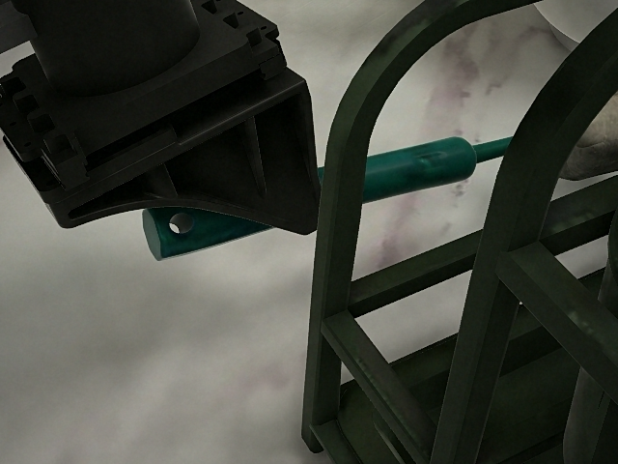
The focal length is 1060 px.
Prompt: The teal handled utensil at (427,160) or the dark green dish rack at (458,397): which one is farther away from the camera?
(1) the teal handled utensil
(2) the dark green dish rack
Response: (1)

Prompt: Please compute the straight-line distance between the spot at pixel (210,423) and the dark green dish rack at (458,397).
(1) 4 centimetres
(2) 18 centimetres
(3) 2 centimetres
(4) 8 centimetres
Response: (2)

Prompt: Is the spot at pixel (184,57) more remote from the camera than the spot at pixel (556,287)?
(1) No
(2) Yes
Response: (2)

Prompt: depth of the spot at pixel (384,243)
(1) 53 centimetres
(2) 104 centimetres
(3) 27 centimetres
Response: (1)

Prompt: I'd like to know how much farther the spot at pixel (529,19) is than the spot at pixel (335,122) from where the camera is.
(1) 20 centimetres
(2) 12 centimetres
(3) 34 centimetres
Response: (3)

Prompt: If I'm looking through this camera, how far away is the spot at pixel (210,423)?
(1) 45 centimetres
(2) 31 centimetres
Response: (1)

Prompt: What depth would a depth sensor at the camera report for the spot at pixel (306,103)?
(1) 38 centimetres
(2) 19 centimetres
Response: (1)

